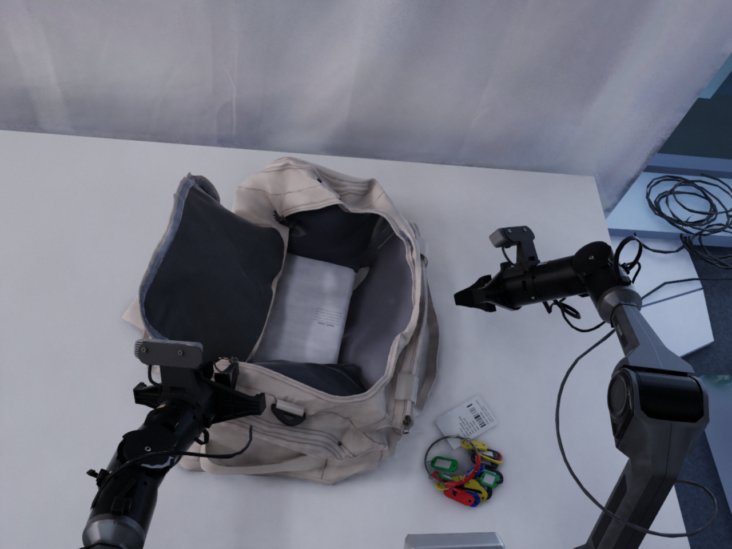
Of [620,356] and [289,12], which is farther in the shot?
[620,356]

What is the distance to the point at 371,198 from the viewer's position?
1.246m

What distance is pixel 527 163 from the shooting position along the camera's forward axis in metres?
1.593

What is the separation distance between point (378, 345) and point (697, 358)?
1.472 m

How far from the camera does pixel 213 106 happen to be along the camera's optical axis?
1399mm

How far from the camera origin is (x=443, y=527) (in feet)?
3.773

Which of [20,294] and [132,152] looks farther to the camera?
[132,152]

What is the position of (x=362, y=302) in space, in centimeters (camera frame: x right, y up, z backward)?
(-0.5, -4.7, -131.3)

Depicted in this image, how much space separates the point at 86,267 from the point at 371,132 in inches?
22.26

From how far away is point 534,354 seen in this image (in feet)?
4.367

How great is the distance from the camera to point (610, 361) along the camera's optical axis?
1353 mm

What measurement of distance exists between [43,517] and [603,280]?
80.4cm

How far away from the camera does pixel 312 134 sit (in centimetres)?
147.7

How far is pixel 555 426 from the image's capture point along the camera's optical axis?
1.269m

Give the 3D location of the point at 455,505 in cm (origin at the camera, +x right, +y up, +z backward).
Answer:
(13.2, -34.0, -117.1)

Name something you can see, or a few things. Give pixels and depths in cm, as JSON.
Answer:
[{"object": "white paper label", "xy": [469, 413], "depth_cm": 124.9}]

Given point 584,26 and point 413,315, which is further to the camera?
point 584,26

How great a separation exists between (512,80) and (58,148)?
793 mm
